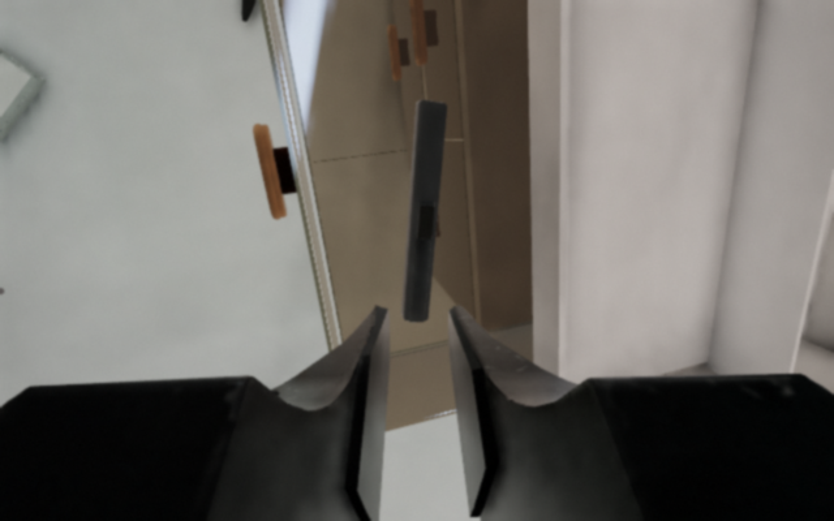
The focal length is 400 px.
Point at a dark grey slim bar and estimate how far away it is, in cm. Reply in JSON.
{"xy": [430, 184], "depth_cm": 18.6}
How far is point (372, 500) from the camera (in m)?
0.097
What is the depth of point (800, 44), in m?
0.133
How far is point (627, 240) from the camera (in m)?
0.159
